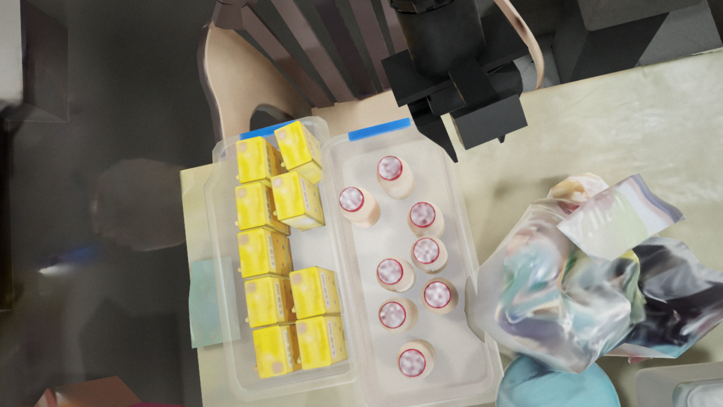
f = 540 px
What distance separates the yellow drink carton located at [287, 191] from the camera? ~57.1 cm
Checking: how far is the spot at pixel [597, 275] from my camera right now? ~43.1 cm
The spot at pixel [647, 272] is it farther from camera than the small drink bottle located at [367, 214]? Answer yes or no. no
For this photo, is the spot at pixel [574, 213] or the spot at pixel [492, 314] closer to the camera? the spot at pixel [574, 213]
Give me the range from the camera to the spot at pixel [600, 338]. ~42.0 cm
